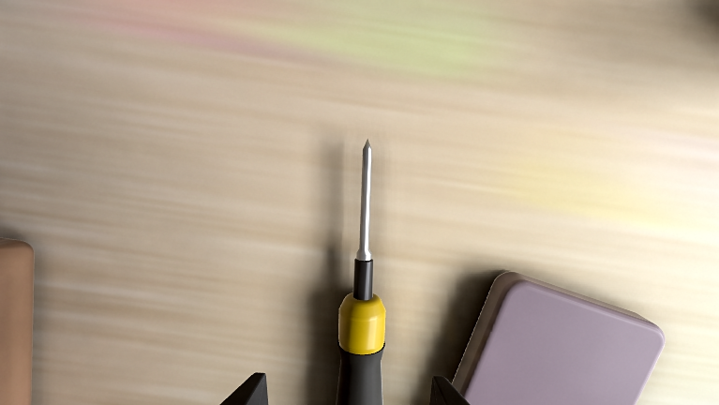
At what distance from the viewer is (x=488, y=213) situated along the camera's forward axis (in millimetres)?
174

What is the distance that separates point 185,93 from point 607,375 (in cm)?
22.7

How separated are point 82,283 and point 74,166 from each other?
5.6 centimetres

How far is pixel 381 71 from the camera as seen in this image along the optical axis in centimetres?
16.6

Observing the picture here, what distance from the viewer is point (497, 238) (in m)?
0.176

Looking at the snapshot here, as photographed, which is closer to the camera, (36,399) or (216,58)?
(216,58)

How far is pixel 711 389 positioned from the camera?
0.185m

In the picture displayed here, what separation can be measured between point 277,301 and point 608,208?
161mm

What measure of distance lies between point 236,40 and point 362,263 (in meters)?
0.112

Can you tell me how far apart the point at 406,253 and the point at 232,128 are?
0.322 feet

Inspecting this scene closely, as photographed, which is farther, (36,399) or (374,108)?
(36,399)

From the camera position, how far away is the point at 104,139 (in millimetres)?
171

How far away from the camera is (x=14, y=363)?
17.1 centimetres

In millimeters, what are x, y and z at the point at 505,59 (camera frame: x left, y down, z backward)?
(-64, -63, -165)

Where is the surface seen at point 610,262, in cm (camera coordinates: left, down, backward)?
(-11.8, 2.8, -17.7)

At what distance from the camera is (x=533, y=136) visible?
16.9 cm

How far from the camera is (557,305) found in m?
0.163

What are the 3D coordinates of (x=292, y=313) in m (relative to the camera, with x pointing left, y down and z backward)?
(0.032, 0.054, -0.182)

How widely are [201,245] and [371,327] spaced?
0.290 ft

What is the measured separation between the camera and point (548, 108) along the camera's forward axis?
167mm
